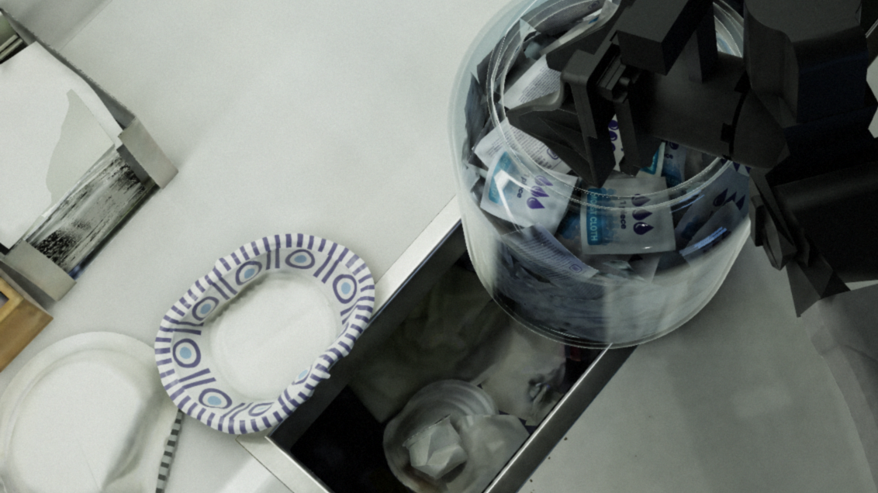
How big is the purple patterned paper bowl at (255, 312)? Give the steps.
Real size ≈ 16.9 cm
Edge pixels: (183, 411), (342, 245)
Size in pixels = √((342 − 183)² + (411 − 245)²) = 230 px
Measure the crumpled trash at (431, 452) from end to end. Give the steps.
Real size ≈ 5.1 cm
Edge pixels: (411, 465), (459, 436)
Size in pixels = √((459 − 411)² + (465 − 436)²) = 56 px
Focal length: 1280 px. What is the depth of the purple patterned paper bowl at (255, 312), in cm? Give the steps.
Depth = focal length × real size / size in pixels = 1280 × 16.9 / 230 = 94.1 cm
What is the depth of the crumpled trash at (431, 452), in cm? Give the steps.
Depth = focal length × real size / size in pixels = 1280 × 5.1 / 56 = 116.6 cm
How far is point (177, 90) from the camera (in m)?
1.06
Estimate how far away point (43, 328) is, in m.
0.99
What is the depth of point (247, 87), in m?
1.05
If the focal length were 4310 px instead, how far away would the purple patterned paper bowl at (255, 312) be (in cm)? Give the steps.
Depth = focal length × real size / size in pixels = 4310 × 16.9 / 230 = 316.7 cm
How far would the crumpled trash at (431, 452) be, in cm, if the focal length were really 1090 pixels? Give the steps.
Depth = focal length × real size / size in pixels = 1090 × 5.1 / 56 = 99.3 cm
